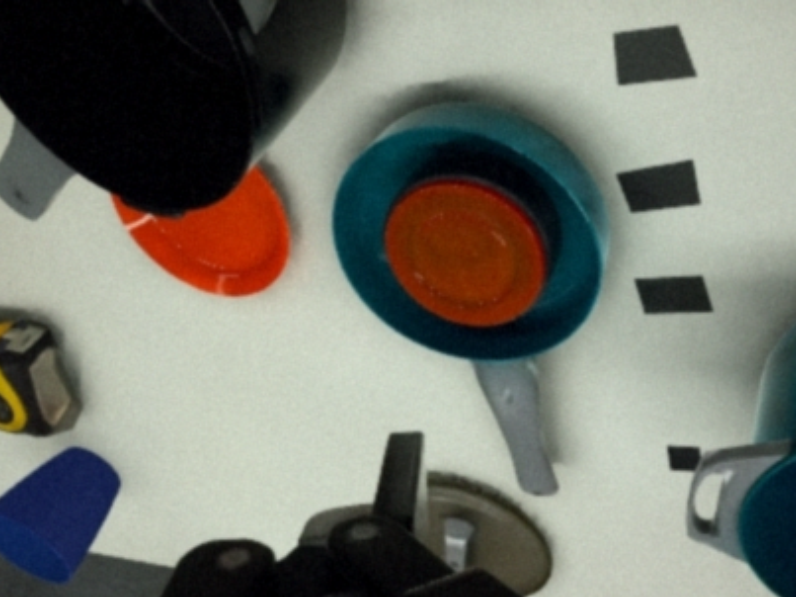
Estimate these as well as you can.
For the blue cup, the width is 6.7 centimetres.
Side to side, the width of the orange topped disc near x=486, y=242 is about 7.0 centimetres.
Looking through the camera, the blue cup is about 57.0 centimetres away.
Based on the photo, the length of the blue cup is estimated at 10.0 centimetres.
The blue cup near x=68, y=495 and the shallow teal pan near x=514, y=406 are 36.3 centimetres apart.
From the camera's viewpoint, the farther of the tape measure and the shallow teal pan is the tape measure.
